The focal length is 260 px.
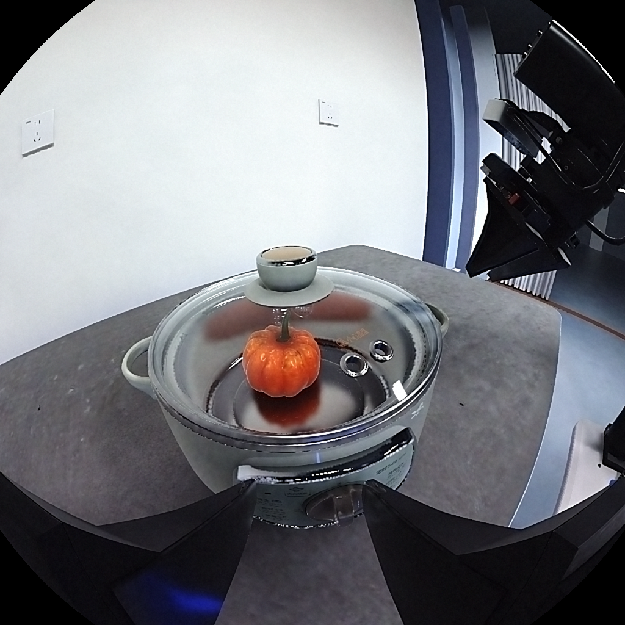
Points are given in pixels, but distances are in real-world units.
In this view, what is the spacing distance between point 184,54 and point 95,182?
0.392m

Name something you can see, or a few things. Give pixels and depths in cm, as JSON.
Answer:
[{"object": "green pot", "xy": [315, 478], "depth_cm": 10.9}, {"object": "clear lid", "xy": [316, 375], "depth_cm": 13.2}]

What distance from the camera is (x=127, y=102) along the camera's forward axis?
0.355 meters

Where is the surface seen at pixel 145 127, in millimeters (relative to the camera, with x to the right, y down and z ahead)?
(-389, -430, 415)

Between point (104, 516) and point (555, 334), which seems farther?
point (555, 334)

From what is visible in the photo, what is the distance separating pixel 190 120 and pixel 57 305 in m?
0.556

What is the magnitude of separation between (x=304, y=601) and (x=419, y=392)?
0.603 feet

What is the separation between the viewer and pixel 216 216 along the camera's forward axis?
24.72 inches

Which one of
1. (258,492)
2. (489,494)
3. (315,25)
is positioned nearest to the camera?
(258,492)

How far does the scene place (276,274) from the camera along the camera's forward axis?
0.175 m

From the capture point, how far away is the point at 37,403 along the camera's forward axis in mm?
250

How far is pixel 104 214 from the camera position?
437 millimetres

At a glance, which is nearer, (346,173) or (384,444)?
(384,444)

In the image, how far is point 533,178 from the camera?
0.122 meters

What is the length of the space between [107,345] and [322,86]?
0.957 m

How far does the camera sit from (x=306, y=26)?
494mm

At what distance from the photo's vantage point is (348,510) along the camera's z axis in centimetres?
10.9

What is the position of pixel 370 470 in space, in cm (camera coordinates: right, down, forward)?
(3.1, 8.4, 11.9)
